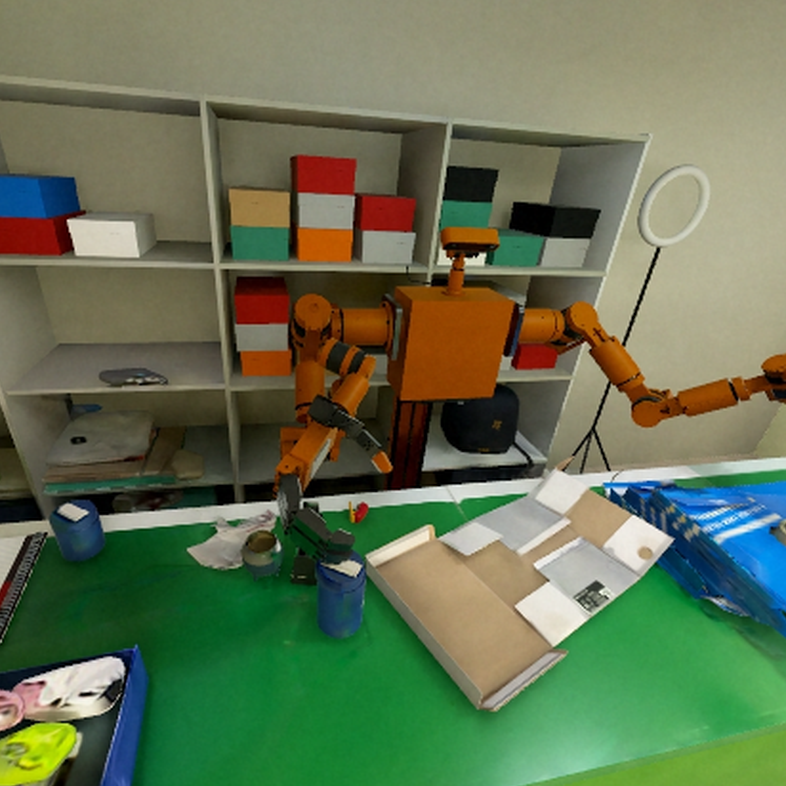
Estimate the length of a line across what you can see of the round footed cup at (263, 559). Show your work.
Real size ≈ 9.1 cm
Edges: (256, 530), (268, 576)
Apparent size = √((268 - 256)² + (576 - 530)²) = 48 px
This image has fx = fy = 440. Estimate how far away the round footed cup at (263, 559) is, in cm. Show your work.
Distance = focal length × real size / apparent size = 440 × 9.1 / 48 = 83.4 cm
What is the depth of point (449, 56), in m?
1.75
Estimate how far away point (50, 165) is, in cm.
165.3
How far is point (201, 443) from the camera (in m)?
2.13
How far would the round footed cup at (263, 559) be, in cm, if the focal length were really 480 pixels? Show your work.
Distance = focal length × real size / apparent size = 480 × 9.1 / 48 = 91.0 cm
